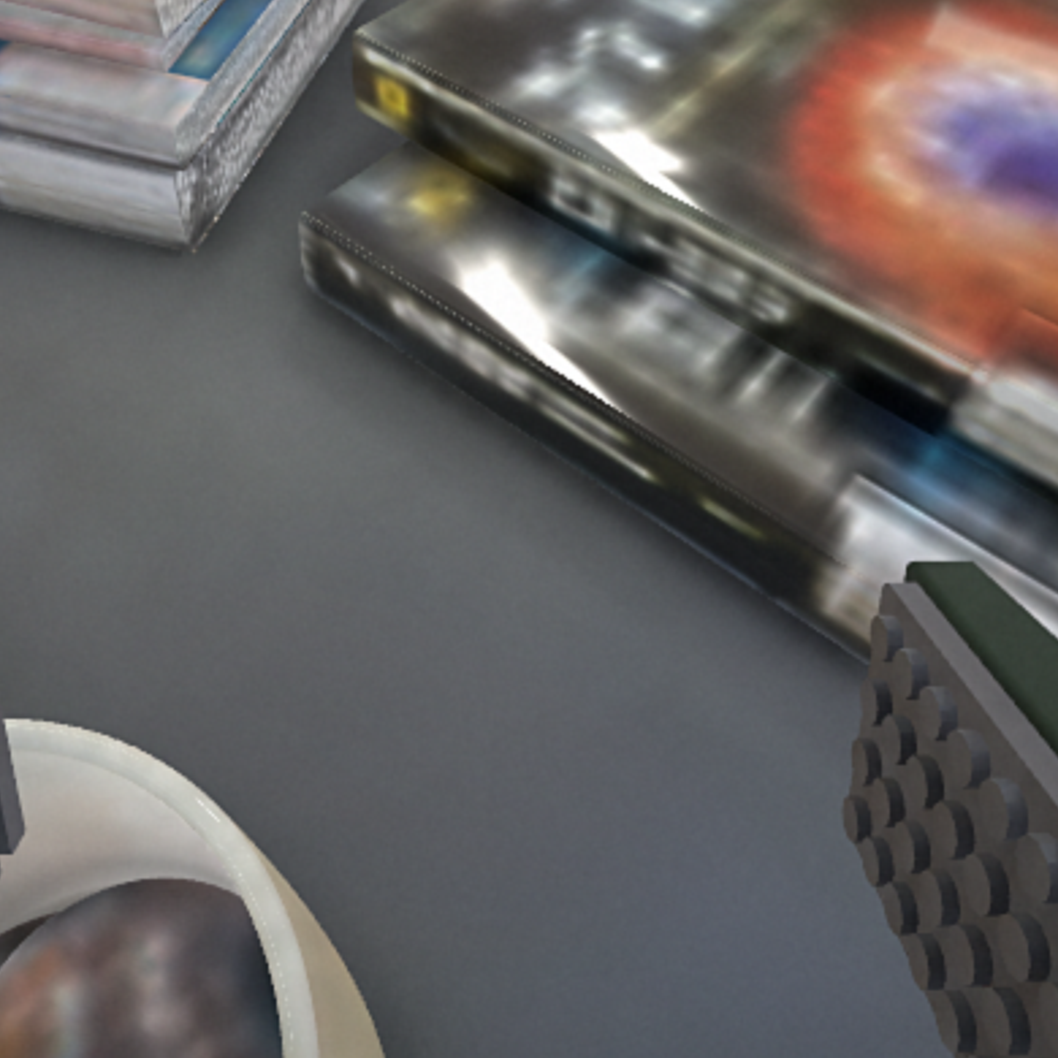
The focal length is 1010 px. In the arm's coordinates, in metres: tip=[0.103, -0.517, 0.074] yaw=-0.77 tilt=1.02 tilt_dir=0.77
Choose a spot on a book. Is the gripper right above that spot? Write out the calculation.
Book: at (671, 104)
Spot straight below the gripper: (425, 978)
Offset right in the image ~ 0.057 m
Offset up in the image ~ 0.188 m
Image right, in the arm's axes = (cos(yaw), sin(yaw)) = (cos(-0.77), sin(-0.77)) = (0.718, -0.696)
Image up, in the arm's axes = (-sin(yaw), cos(yaw)) = (0.696, 0.718)
Move = offset right * image right + offset up * image up = 0.057 * (0.718, -0.696) + 0.188 * (0.696, 0.718) = (0.172, 0.095) m
Target = tip + move = (0.103, -0.517) + (0.172, 0.095) = (0.275, -0.422) m
Distance to move = sqrt(0.172**2 + 0.095**2) = 0.196 m
Lined up (within 0.02 m)? 0.196 >= 0.02, so no
